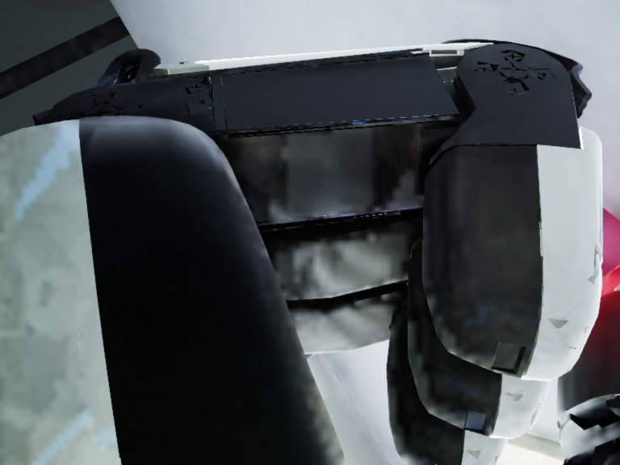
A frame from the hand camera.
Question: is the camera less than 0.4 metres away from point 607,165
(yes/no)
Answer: Yes

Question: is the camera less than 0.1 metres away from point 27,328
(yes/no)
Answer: Yes

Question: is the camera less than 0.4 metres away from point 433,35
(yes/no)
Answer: Yes

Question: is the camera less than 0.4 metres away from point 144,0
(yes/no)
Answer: Yes

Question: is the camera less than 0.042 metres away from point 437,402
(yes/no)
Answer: No

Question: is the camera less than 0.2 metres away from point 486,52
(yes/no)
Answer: Yes

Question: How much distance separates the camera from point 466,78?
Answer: 0.096 metres

